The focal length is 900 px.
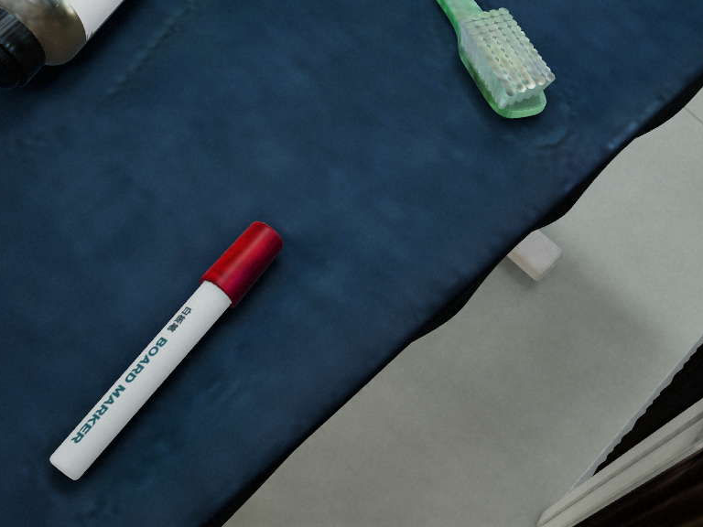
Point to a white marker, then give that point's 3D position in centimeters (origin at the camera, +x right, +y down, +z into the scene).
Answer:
(142,375), at (-9.1, 4.9, 39.5)

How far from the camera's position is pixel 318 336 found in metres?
0.429

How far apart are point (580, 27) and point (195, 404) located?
1.051ft

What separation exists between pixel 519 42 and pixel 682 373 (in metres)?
0.746

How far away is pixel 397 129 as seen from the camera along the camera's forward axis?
489 millimetres

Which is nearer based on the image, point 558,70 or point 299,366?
point 299,366

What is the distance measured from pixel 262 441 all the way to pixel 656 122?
0.329m

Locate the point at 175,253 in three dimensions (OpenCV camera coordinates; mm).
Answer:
(-86, -5, 442)

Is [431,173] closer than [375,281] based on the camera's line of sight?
No

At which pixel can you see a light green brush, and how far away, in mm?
(502, 81), 476 mm

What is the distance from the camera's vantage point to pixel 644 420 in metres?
1.042

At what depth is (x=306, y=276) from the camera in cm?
44.3

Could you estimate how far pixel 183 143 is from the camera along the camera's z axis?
0.471 meters

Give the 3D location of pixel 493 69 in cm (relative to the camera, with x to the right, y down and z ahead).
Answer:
(7.7, -10.4, 48.0)

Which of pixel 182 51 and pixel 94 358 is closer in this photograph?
pixel 94 358

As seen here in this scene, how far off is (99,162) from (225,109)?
0.236ft

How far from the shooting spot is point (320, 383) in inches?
16.49

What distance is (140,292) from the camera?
43.1 centimetres

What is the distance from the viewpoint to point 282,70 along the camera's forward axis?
1.637 ft
